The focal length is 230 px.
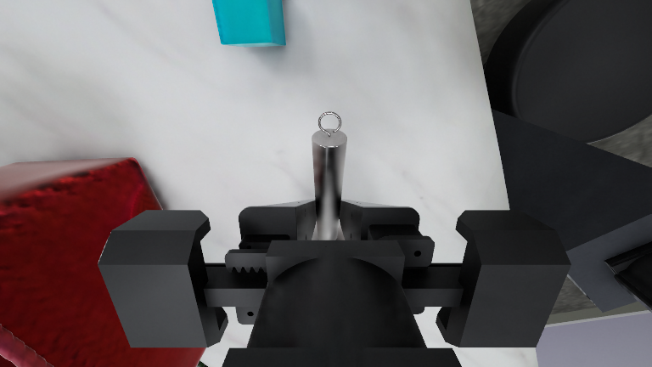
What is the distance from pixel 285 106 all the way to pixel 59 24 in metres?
0.23

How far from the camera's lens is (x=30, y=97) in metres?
0.26

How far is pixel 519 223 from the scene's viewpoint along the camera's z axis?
0.312ft

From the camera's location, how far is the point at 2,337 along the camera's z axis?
0.530 feet

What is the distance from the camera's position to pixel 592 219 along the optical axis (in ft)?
0.91

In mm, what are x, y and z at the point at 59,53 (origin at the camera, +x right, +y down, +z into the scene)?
(-267, -131, 229)

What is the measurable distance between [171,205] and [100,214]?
3.29 inches

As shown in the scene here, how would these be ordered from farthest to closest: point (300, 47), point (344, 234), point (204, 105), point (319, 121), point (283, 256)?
point (204, 105)
point (300, 47)
point (344, 234)
point (319, 121)
point (283, 256)

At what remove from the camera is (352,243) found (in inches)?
3.38

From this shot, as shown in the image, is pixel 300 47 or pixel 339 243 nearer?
pixel 339 243

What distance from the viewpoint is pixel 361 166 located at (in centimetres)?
25.1

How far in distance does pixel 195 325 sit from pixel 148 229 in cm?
4.4

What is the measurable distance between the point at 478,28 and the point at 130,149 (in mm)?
994

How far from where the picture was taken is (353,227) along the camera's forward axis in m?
0.13

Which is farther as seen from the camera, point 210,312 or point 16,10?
point 16,10

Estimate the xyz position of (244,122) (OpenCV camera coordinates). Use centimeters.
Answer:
(-8.6, -6.4, 24.2)

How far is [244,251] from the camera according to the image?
0.10 metres
